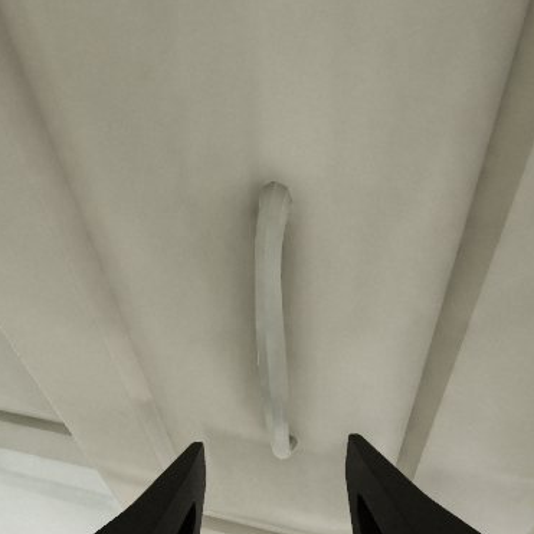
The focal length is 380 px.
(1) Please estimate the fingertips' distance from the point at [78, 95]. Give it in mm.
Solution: 100 millimeters
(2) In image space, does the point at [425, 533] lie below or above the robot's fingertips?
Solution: below
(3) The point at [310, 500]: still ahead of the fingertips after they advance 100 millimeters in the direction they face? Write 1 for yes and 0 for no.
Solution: 0
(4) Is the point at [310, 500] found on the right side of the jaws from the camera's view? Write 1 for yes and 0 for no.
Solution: 1
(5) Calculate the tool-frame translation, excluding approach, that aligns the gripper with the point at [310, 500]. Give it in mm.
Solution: 16 millimeters to the right, 67 millimeters down
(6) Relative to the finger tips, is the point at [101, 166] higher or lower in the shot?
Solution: higher
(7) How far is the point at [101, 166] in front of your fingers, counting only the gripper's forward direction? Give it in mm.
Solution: 18 millimeters
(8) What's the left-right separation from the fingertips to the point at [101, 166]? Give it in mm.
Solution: 42 millimeters to the left
